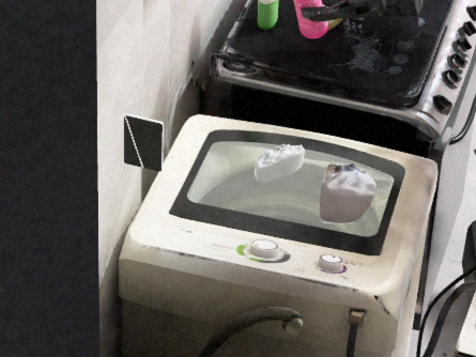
The span of the translucent whitish bag at 343,183 from edge to edge is 0.11 m.
From where the picture was taken, the white knob at 267,251 is about 3.47 m away.
